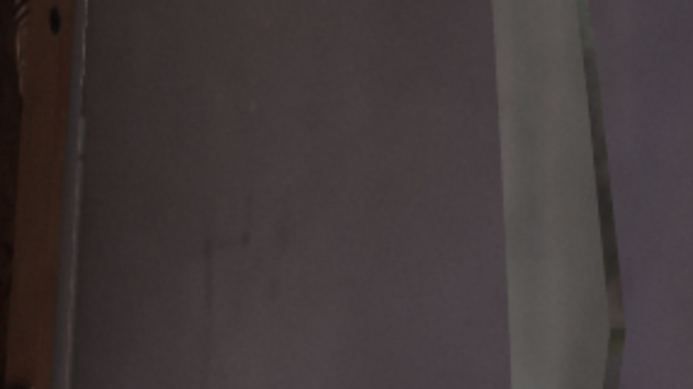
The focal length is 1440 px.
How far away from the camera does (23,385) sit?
0.45 metres

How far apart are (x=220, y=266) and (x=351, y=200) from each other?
0.161 ft

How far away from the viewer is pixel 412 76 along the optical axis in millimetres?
479

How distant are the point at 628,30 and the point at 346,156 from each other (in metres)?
0.10

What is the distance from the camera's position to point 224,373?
48.3 cm

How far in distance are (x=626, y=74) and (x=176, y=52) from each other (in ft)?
0.49

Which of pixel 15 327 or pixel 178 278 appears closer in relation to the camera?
pixel 15 327

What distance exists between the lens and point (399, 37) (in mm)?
480

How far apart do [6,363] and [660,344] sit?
0.671ft

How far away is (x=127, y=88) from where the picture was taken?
491 mm

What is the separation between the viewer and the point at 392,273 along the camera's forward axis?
477 mm

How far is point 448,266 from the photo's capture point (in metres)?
0.47

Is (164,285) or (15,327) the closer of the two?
(15,327)

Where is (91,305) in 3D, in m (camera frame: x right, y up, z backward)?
(-0.085, -0.037, -0.490)

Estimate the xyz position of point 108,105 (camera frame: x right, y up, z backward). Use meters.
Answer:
(-0.080, 0.030, -0.492)

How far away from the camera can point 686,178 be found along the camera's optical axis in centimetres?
46.5
